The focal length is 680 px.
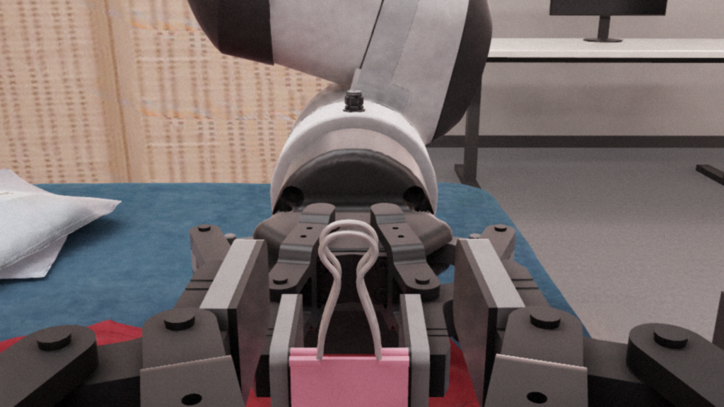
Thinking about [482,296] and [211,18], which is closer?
[482,296]

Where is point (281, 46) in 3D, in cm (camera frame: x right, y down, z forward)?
(-4.7, -9.1, 39.3)

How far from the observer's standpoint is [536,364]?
9.1 centimetres

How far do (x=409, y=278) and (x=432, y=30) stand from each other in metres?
0.192

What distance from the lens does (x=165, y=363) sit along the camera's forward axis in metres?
0.101

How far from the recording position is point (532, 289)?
137mm

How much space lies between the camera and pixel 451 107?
0.408 metres

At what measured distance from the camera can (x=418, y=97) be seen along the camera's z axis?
0.399m

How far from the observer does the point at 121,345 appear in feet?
0.379

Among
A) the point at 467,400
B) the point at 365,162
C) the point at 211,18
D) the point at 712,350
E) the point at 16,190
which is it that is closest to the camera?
the point at 712,350

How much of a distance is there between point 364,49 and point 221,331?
11.32 inches

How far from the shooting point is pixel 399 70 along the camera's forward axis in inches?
15.40

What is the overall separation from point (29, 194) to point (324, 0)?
1.817 feet

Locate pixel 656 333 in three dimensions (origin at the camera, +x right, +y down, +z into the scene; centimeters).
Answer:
(4.6, 2.0, 10.6)

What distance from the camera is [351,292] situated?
262mm

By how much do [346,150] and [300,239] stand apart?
0.206 feet

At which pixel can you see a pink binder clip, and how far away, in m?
[391,387], 0.186 m

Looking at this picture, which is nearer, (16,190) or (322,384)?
(322,384)
